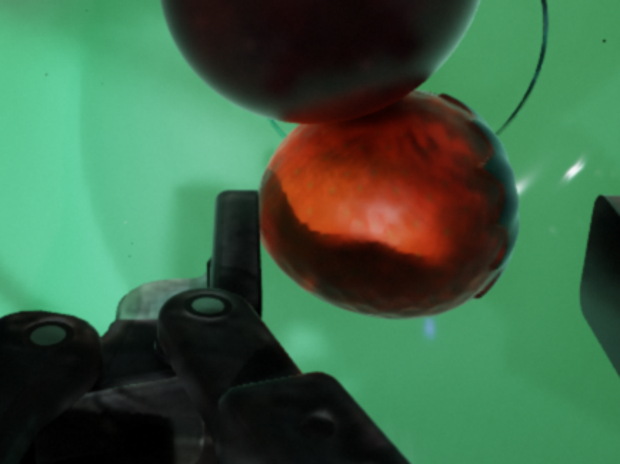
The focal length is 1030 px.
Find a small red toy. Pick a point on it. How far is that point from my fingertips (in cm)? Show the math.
Where the fingertips would meet: pixel (416, 233), depth ≈ 17.4 cm
Small red toy: pixel (407, 207), depth ≈ 16.7 cm
Ahead = object depth - fingertip depth = 16.7 - 17.4 = -0.7 cm
Right of the fingertips ≈ -0.3 cm
Down from the fingertips ≈ -0.4 cm
Straight-line distance = √(ahead² + right² + down²) = √((-0.7)² + (-0.3)² + (-0.4)²) = 0.9 cm
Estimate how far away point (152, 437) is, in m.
0.122
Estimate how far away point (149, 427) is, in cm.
12.1
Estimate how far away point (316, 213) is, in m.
0.173
